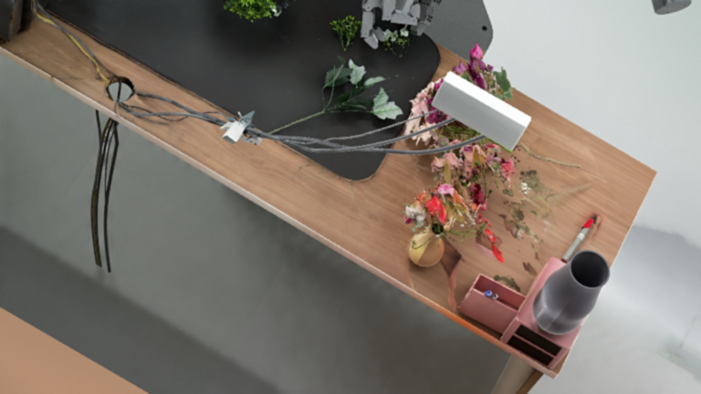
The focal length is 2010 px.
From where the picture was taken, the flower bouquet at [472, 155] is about 12.1 feet away.
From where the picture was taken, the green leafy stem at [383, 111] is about 12.6 feet away.
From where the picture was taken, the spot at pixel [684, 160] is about 16.0 feet away.
